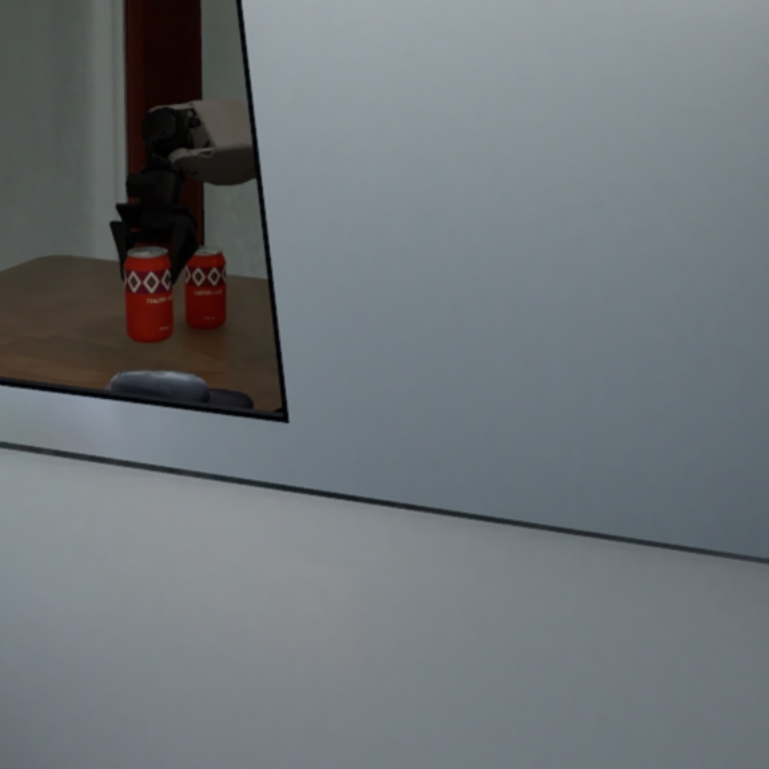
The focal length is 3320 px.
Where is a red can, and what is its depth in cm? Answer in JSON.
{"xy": [150, 282], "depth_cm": 445.9}
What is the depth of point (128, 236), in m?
4.521
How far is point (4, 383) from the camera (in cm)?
403.9
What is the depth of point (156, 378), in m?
4.023
